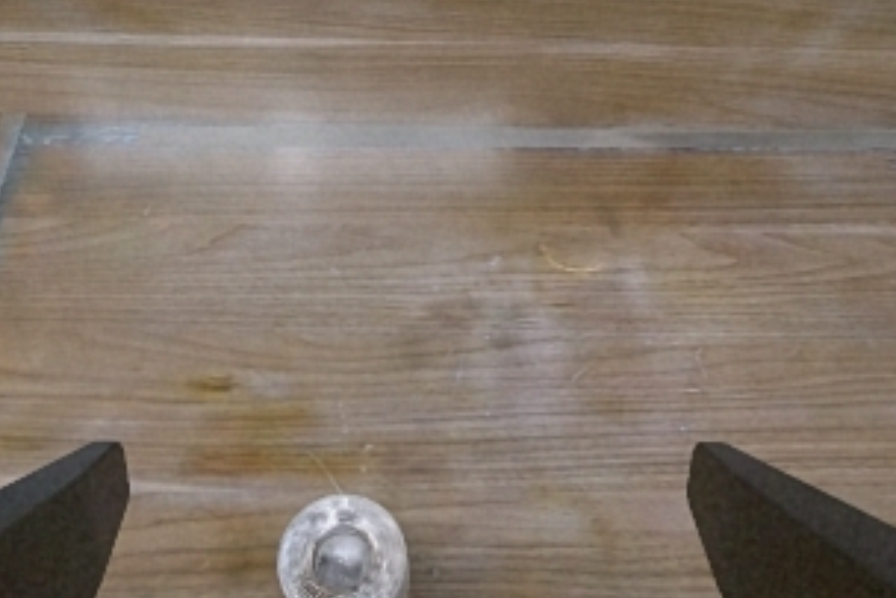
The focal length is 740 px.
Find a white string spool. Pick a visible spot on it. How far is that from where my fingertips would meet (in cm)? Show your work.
Where the fingertips would meet: at (407, 474), depth: about 11.5 cm
White string spool: at (343, 540), depth: about 28.3 cm
Ahead = object depth - fingertip depth = 28.3 - 11.5 = 16.8 cm
Right of the fingertips: about -2.3 cm
Down from the fingertips: about 6.3 cm
Straight-line distance = sqrt(ahead^2 + right^2 + down^2) = sqrt(16.8^2 + (-2.3)^2 + 6.3^2) = 18.1 cm
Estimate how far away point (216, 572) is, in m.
0.366
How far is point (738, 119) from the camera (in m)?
0.535
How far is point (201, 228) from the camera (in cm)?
47.4
